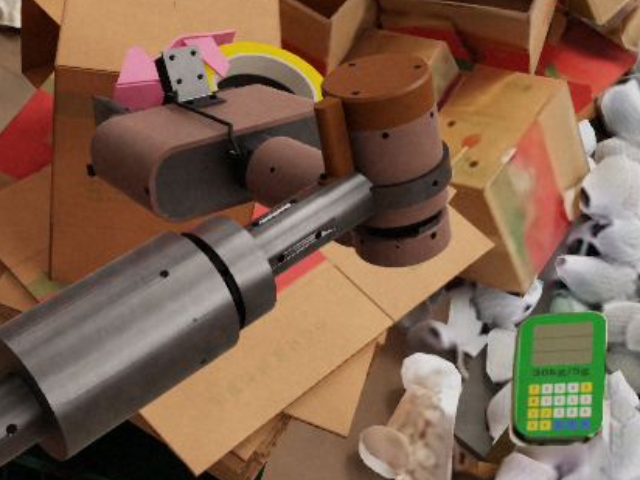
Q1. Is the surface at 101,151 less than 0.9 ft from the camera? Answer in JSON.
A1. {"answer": false}

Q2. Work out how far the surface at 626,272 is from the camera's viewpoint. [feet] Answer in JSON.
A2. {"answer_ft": 7.0}

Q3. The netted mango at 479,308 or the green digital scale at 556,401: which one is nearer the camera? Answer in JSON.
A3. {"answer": "green digital scale"}

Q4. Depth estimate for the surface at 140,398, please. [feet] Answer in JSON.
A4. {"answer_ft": 1.4}

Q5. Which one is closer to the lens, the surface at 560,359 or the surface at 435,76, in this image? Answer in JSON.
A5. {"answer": "surface at 560,359"}

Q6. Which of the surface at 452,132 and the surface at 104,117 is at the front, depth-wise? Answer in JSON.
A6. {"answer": "surface at 104,117"}

